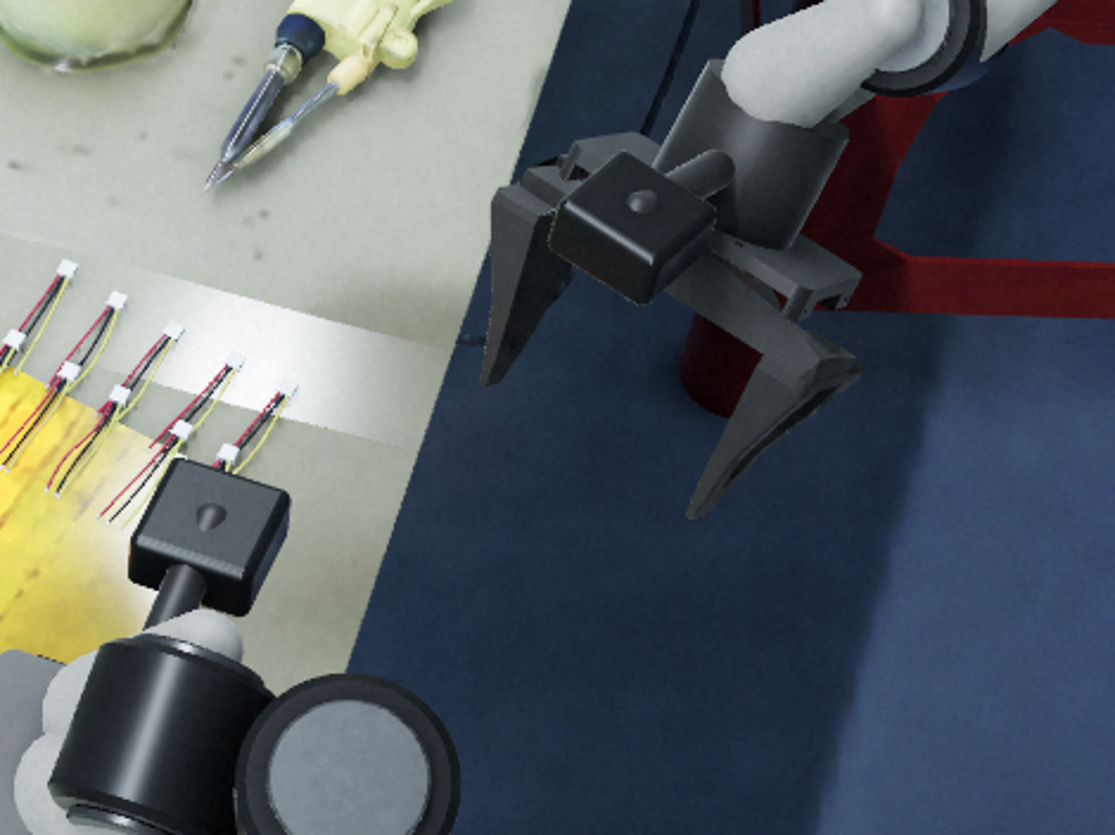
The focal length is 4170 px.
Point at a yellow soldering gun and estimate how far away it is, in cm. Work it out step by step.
Pixel: (319, 22)
Edge pixels: (280, 21), (329, 99)
Size in pixels = sqrt((329 - 280)**2 + (99 - 21)**2) = 92 px
Real size ~ 3.8 cm
Distance = focal length * real size / size in pixels = 4170 * 3.8 / 92 = 172.2 cm
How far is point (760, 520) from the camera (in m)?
2.471
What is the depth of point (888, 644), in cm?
243.9
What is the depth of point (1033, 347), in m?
2.540
